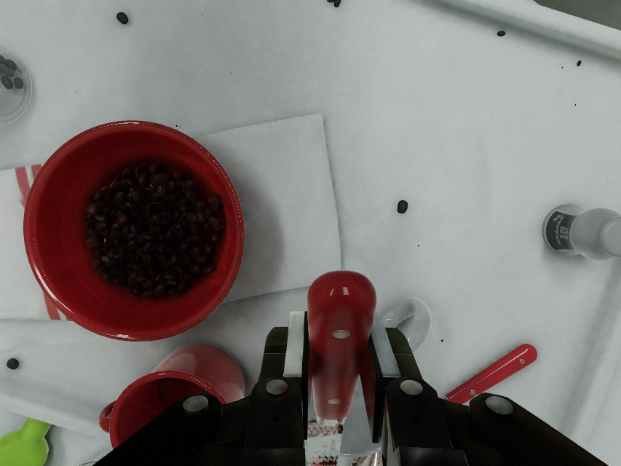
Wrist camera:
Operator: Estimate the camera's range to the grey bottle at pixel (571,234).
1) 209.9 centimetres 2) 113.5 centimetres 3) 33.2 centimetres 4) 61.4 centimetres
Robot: 3)
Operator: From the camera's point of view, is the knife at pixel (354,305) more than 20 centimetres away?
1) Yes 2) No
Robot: 2)
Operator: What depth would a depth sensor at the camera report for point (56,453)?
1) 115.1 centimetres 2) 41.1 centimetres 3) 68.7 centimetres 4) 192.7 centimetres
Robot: 2)
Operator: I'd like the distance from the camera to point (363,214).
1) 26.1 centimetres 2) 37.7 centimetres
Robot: 2)
